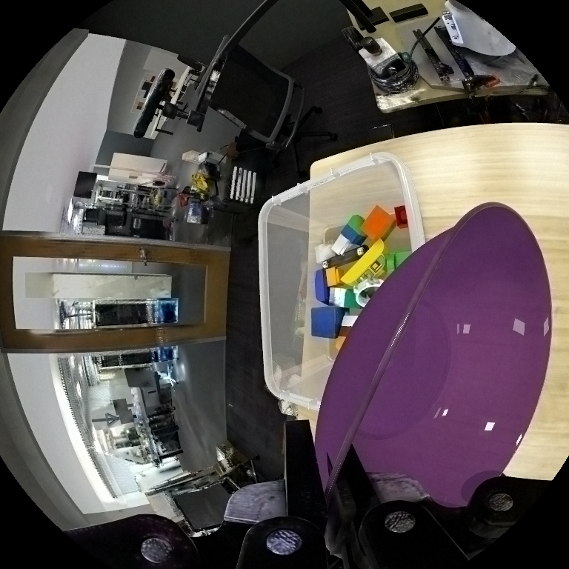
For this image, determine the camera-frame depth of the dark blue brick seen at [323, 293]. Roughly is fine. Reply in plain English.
About 40 centimetres.
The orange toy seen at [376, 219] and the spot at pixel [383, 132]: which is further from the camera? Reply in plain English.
The spot at pixel [383, 132] is further.
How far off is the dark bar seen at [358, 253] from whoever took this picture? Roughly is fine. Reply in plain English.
Roughly 36 centimetres from the viewpoint.
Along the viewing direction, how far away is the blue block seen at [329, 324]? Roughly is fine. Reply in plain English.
Its depth is about 38 centimetres.
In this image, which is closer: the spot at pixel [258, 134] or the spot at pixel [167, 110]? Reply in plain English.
That would be the spot at pixel [167, 110].
